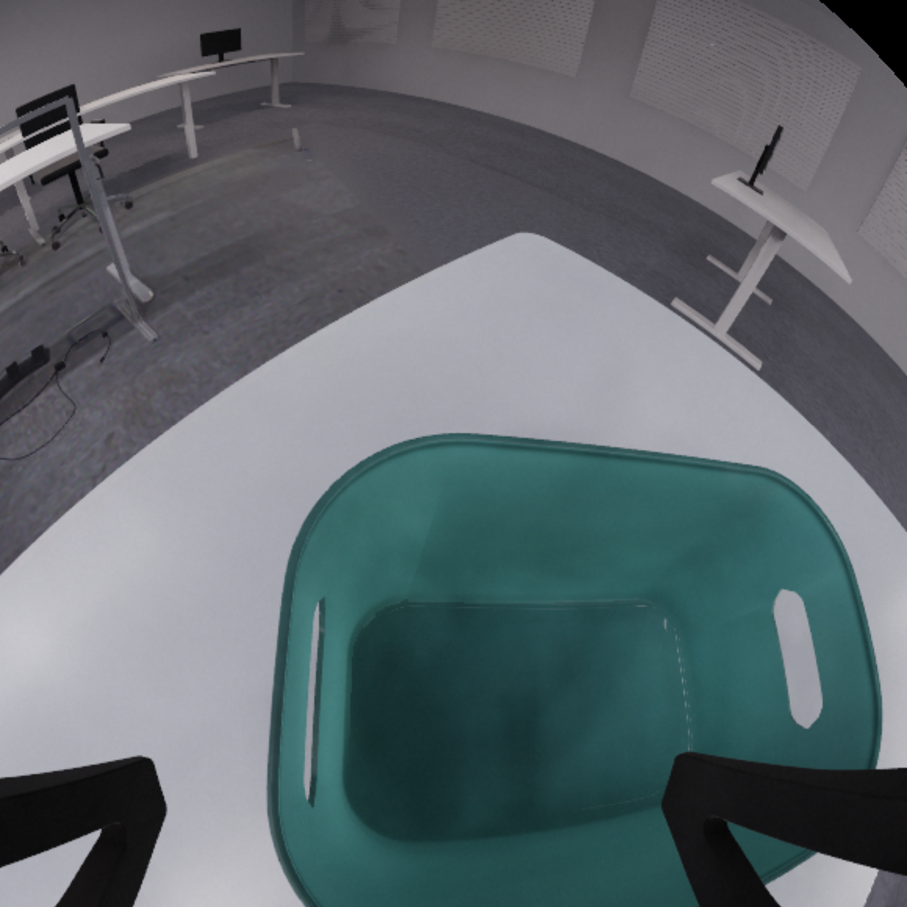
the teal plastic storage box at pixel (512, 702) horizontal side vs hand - Right.
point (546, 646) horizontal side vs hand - Right.
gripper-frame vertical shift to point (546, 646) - Down: 4.5 centimeters.
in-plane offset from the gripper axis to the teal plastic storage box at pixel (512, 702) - Right: 6.0 centimeters; down: 7.3 centimeters.
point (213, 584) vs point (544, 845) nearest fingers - Point (544, 845).
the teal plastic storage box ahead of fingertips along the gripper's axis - 17.2 centimeters.
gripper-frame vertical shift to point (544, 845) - Down: 12.2 centimeters.
